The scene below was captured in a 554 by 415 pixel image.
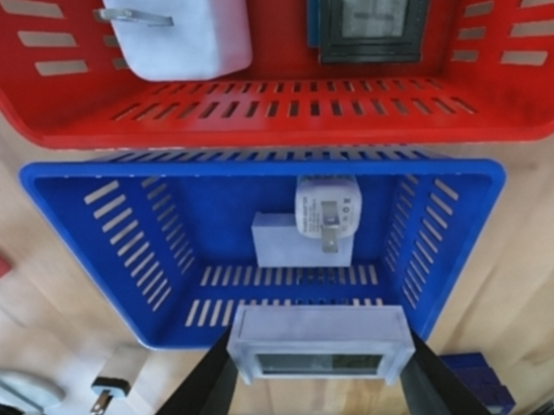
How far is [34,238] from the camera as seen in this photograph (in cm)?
18.9

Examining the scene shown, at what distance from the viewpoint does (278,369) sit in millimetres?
93

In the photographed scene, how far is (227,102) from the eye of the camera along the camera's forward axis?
8.9 cm

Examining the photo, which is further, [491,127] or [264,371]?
[264,371]

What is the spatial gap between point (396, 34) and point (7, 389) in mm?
490

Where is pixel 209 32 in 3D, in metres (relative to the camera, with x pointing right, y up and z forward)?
(-0.016, 0.044, 0.063)

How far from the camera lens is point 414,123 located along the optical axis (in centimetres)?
6.3

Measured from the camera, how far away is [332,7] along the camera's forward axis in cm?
6.9

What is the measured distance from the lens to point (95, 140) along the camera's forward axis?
0.075 m

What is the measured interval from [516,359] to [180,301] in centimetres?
33.7

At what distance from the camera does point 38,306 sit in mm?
237

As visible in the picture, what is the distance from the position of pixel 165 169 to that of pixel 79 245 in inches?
2.08

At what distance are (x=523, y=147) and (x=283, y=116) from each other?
133mm

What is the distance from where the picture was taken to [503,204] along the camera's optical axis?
0.128 meters

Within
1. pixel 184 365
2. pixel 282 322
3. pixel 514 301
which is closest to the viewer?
pixel 282 322

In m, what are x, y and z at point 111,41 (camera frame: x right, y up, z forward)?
(-0.068, 0.071, 0.113)
